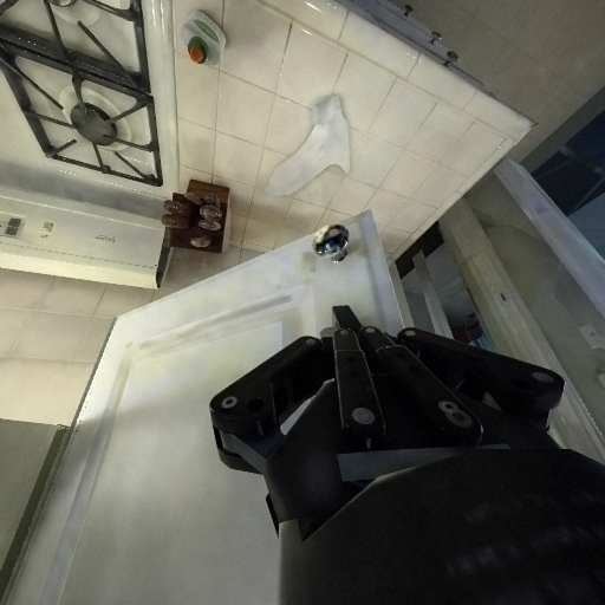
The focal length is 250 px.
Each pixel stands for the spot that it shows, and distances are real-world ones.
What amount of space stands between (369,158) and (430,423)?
0.710 m

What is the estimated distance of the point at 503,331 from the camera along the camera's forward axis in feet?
4.445

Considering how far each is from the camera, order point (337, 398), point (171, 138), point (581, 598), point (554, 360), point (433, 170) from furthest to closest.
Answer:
point (554, 360) > point (433, 170) > point (171, 138) > point (337, 398) > point (581, 598)

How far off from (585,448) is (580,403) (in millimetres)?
183

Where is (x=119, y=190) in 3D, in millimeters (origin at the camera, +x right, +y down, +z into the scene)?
(-507, -310, 692)

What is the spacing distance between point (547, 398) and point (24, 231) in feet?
2.810

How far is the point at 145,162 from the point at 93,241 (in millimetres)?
254

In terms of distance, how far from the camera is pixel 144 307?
0.338 meters

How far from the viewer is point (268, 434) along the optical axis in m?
0.082

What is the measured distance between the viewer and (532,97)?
1.315 metres

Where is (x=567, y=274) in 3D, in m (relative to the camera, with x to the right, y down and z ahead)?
(1.320, -0.138, 1.240)

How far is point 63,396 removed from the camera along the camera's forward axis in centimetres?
52.1

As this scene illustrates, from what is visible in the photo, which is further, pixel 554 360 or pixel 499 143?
pixel 554 360

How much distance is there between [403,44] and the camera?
0.464 metres

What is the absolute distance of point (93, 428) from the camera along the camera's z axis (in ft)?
0.870

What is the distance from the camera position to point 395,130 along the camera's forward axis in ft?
1.923

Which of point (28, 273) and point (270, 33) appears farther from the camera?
point (28, 273)
